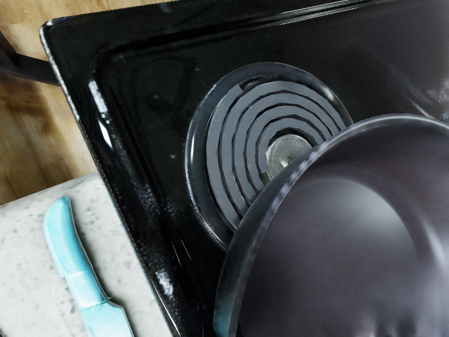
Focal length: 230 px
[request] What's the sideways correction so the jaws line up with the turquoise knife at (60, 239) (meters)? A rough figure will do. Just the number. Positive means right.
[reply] -0.12
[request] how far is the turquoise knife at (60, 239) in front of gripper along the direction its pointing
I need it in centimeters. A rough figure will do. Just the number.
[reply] 4
